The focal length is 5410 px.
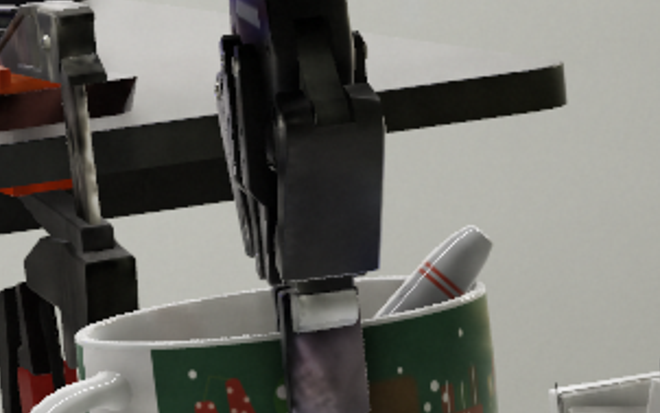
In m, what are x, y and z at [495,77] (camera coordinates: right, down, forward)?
(0.059, -0.046, 1.950)

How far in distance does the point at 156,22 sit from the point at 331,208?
0.896 m

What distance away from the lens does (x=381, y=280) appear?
5.283 ft

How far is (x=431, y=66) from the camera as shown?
2.006 m

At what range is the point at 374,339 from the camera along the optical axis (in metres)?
1.510

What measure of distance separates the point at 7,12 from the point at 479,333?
50.5cm

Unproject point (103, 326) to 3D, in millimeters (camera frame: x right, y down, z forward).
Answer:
(-66, 35, 1584)

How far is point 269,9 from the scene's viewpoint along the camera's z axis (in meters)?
1.458

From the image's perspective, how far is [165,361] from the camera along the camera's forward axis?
151.4 cm

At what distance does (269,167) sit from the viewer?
1.482 m

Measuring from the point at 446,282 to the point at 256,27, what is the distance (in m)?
0.121

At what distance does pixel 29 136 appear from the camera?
190.8 centimetres

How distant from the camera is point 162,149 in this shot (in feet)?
6.270

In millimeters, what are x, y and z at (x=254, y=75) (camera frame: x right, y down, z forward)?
(-21, -36, 1477)

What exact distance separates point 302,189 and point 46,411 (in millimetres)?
116

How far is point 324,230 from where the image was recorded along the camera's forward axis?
1.459 meters
